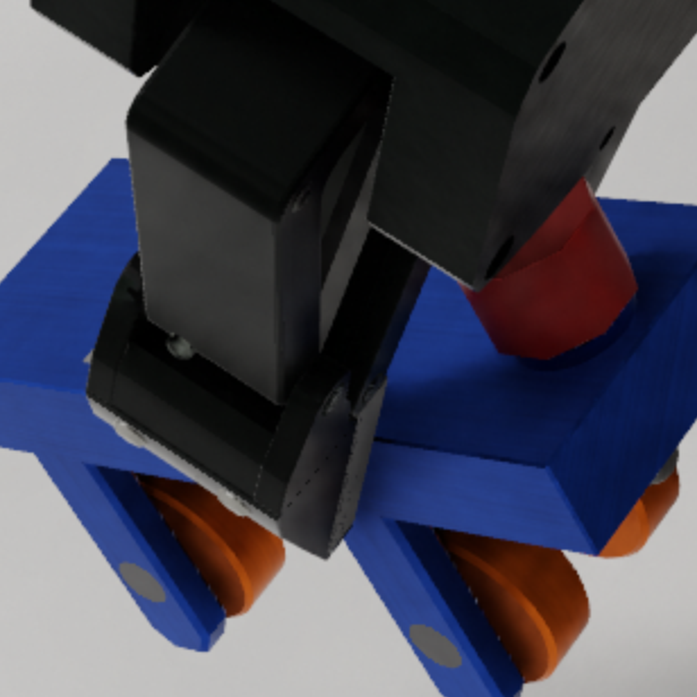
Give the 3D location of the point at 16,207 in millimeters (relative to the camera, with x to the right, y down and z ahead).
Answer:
(-75, -32, 758)

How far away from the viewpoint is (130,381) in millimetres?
374

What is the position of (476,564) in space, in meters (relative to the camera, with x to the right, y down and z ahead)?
(0.016, 0.027, 0.418)

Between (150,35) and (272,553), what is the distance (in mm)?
145

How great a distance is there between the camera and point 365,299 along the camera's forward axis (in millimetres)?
369

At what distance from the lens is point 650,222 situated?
0.404m

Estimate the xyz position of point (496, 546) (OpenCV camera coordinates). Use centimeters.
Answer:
(1.8, 2.5, 41.9)

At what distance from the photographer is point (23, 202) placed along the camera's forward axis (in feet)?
2.488

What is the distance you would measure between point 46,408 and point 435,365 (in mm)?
66

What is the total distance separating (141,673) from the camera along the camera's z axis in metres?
0.600

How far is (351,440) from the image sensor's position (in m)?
0.386

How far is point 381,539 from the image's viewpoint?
414 millimetres

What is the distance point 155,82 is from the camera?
0.323 meters

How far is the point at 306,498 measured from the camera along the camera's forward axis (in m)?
0.383
